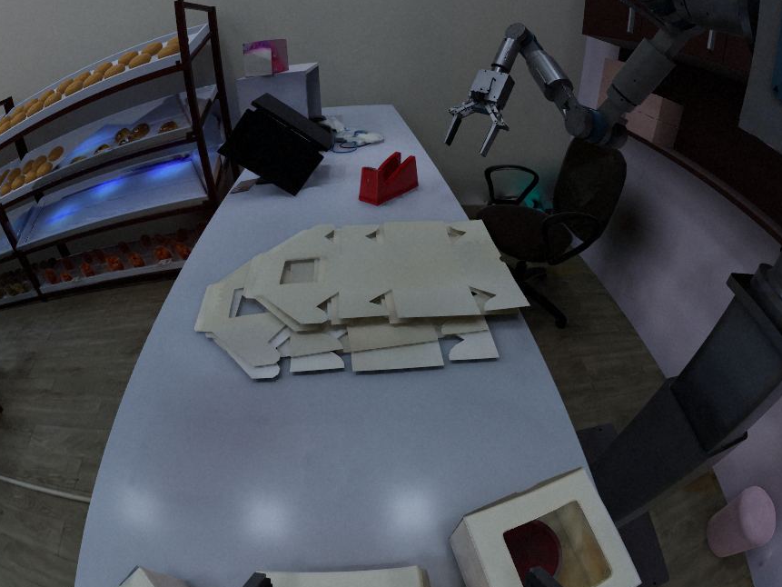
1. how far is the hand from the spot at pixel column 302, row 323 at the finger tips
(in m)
0.418 metres
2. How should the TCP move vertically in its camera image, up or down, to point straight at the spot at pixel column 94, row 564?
down
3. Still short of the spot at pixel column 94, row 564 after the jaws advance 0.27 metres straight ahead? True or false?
false
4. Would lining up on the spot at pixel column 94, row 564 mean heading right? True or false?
false
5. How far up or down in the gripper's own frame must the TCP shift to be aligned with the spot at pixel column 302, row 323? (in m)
0.163 metres up
